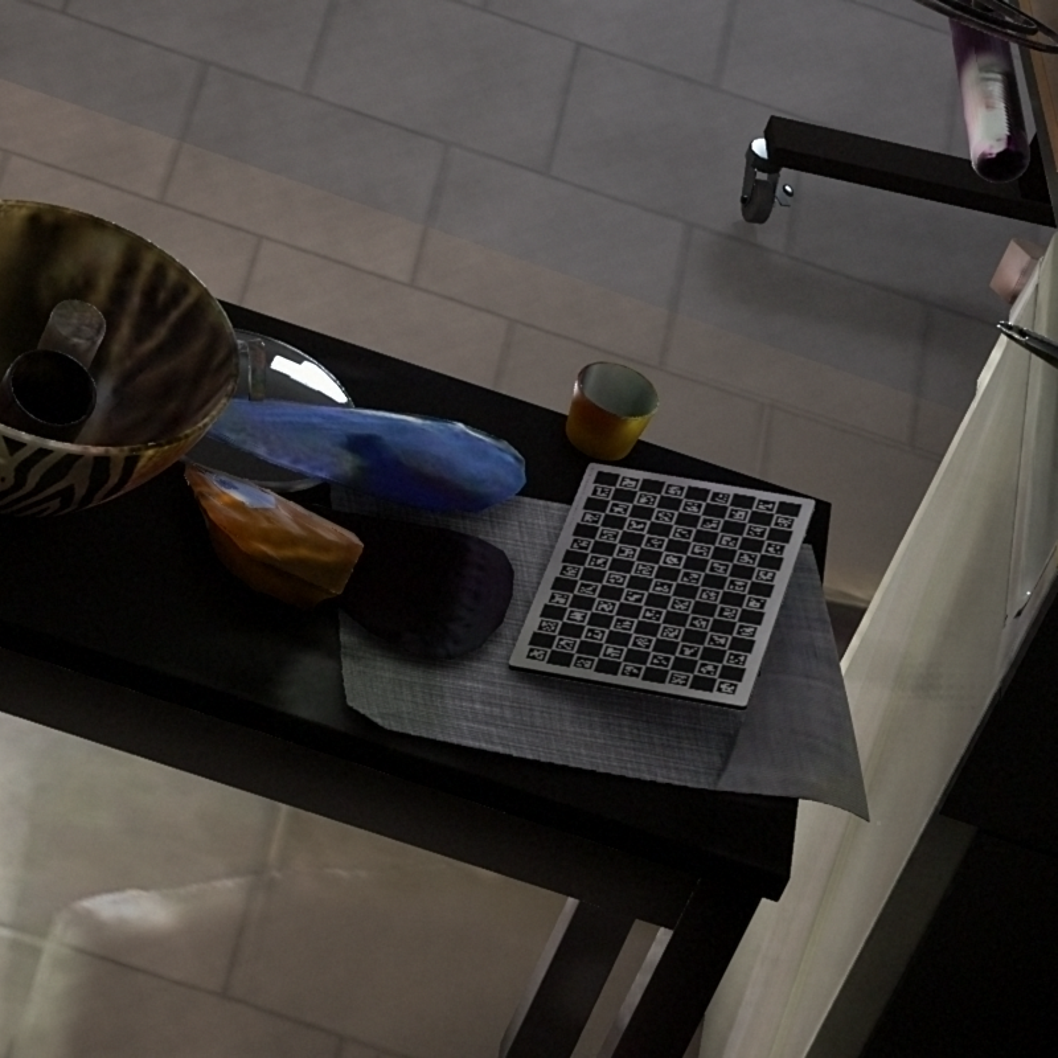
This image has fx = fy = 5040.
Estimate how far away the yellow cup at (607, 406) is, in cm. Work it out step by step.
Physical span ≈ 8.7 cm
Edges: (579, 449), (632, 369)
Span in pixels = √((632 - 579)² + (449 - 369)²) = 96 px
Distance from the camera = focal length · physical span / span in pixels = 5040 · 8.7 / 96 = 456.8 cm
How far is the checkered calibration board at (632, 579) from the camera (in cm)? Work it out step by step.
Physical span ≈ 20.1 cm
Edges: (547, 565), (781, 606)
Span in pixels = √((781 - 547)² + (606 - 565)²) = 238 px
Distance from the camera = focal length · physical span / span in pixels = 5040 · 20.1 / 238 = 425.6 cm
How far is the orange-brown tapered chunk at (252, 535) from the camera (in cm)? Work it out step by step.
Physical span ≈ 13.7 cm
Edges: (201, 509), (346, 582)
Span in pixels = √((346 - 201)² + (582 - 509)²) = 162 px
Distance from the camera = focal length · physical span / span in pixels = 5040 · 13.7 / 162 = 426.2 cm
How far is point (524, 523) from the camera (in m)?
4.314
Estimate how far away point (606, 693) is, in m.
4.177
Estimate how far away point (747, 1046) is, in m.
4.690
